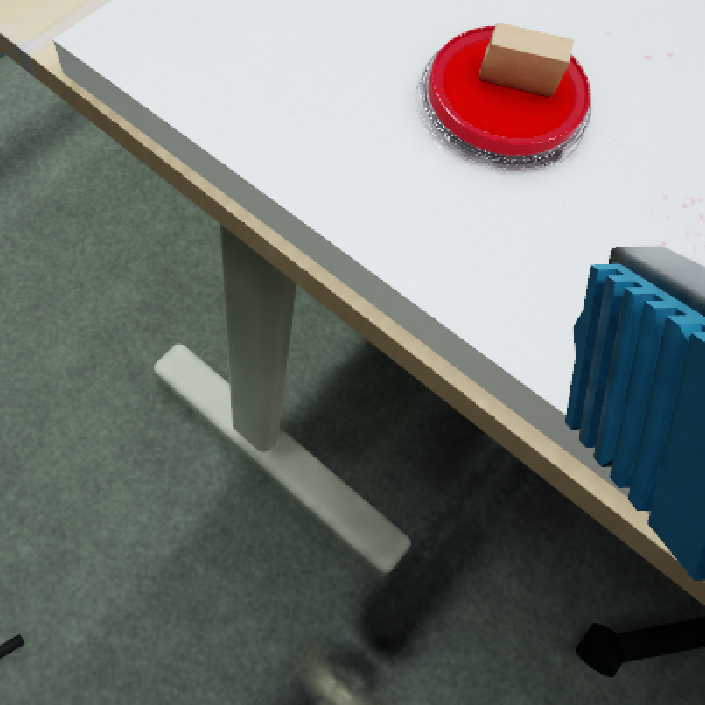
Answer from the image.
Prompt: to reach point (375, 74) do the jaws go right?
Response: Yes.

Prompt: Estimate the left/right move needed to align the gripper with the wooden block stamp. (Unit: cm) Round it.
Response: Right by 13 cm.

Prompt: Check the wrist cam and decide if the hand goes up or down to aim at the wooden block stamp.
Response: Up.

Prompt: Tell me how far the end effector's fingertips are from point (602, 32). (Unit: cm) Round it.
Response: Approximately 38 cm.

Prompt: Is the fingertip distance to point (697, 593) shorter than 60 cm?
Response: Yes.

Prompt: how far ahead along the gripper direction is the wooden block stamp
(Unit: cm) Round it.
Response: Approximately 27 cm.

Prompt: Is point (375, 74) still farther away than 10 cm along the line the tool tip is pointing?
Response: Yes.

